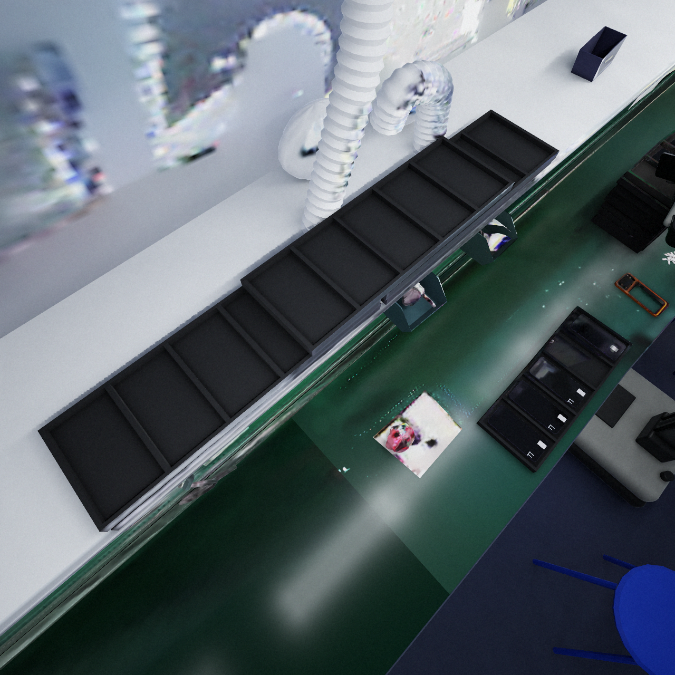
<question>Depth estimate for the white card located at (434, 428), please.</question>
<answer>1180 mm</answer>
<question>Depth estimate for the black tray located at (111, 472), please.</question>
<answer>602 mm</answer>
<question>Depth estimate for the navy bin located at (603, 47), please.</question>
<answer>1097 mm</answer>
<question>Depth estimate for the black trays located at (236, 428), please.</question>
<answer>654 mm</answer>
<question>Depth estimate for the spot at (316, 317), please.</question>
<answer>696 mm</answer>
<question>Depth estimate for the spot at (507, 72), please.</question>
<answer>1089 mm</answer>
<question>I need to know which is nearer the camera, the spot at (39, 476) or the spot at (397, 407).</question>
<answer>The spot at (39, 476)</answer>
